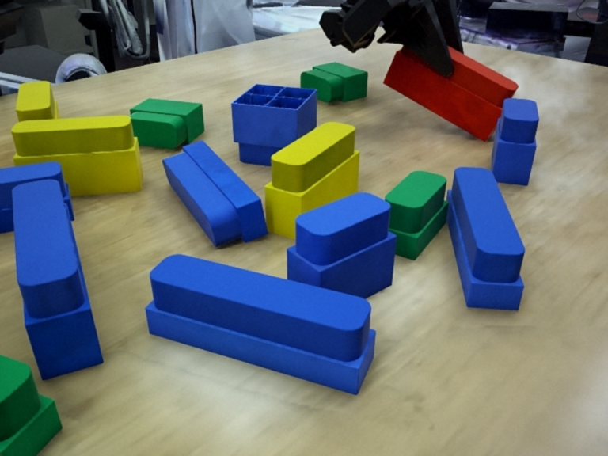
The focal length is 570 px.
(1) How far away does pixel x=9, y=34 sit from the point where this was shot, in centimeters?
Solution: 69.0 cm
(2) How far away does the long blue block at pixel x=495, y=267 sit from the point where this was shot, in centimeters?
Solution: 33.9 cm
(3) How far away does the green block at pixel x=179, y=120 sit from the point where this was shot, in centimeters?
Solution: 56.2 cm
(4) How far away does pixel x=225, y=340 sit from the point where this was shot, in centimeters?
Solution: 30.9 cm
